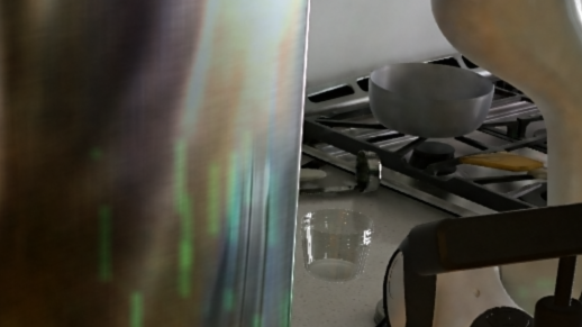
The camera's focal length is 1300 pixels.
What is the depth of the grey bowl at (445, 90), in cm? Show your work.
Physical size ≈ 17.0 cm
Edge pixels: (369, 100), (492, 100)
Size in the image = 492 − 369 = 123 px
Distance from the camera = focal length × physical size / size in the image = 1300 × 17.0 / 123 = 179.7 cm
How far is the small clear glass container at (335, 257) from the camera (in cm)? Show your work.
Physical size ≈ 7.8 cm
Edge pixels: (302, 246), (370, 246)
Size in the image = 370 − 302 = 68 px
Distance from the camera = focal length × physical size / size in the image = 1300 × 7.8 / 68 = 149.1 cm
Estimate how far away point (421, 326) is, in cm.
100.5
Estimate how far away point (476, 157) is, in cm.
173.0
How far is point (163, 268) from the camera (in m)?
0.782
